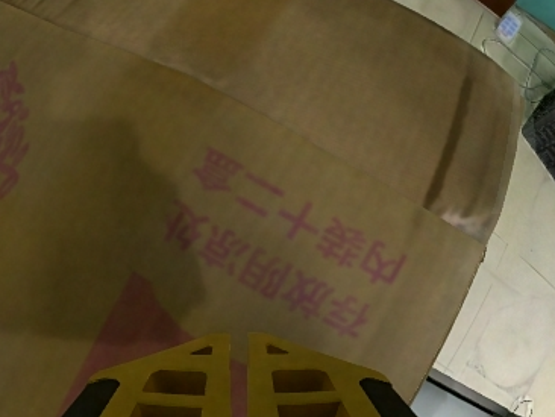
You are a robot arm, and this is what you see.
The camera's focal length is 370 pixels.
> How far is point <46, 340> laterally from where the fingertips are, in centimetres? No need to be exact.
left 8 cm
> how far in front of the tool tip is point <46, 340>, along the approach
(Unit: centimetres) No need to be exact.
3 cm
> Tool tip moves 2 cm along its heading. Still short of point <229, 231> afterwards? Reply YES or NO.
YES
